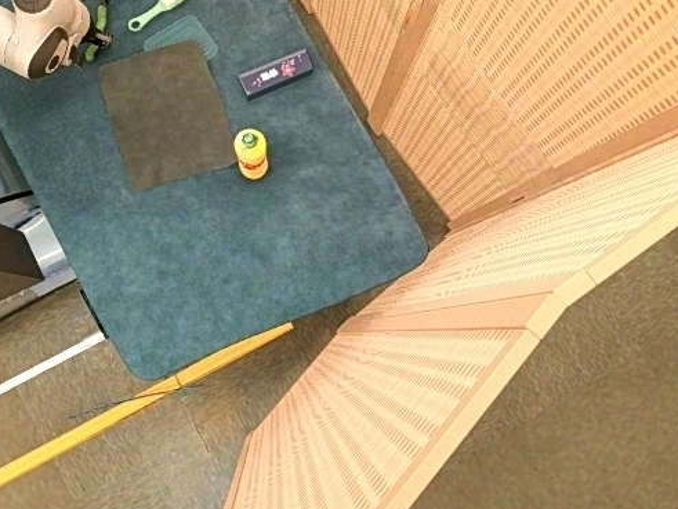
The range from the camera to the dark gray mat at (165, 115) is 1.51 metres.
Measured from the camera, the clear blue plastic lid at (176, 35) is 1.53 metres away.
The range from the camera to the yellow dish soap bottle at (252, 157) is 1.33 metres.
